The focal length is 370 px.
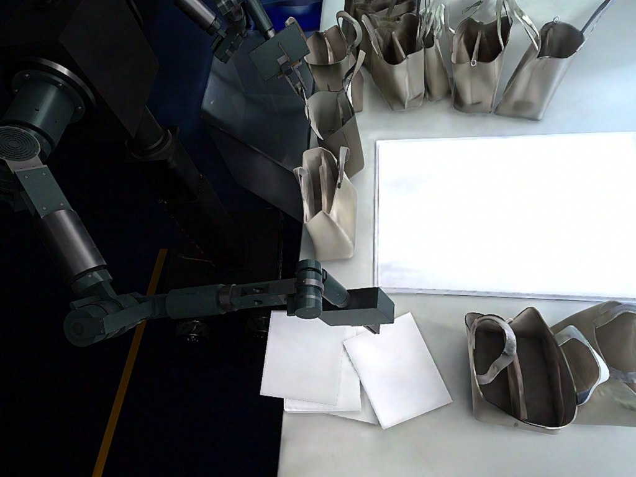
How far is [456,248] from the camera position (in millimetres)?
1135

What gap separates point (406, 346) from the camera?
3.267 ft

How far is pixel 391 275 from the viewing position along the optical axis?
1119mm

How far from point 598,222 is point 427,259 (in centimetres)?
53.0

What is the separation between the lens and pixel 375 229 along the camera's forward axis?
1.218m

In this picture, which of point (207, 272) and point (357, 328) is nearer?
point (357, 328)

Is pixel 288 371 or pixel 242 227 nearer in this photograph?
pixel 288 371

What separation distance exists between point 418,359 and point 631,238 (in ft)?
2.409

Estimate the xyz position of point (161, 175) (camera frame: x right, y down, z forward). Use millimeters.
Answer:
(-516, -208, 1208)

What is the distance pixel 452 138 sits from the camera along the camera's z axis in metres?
1.375

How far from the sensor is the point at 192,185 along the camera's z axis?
130.4cm

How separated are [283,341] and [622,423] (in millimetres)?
787

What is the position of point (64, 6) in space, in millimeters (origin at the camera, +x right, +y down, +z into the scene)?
(-543, -497, 787)

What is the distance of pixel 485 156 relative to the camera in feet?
4.276

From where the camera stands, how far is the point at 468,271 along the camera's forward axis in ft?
3.582

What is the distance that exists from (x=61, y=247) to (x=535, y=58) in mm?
1418

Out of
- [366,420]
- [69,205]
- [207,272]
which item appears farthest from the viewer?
[207,272]
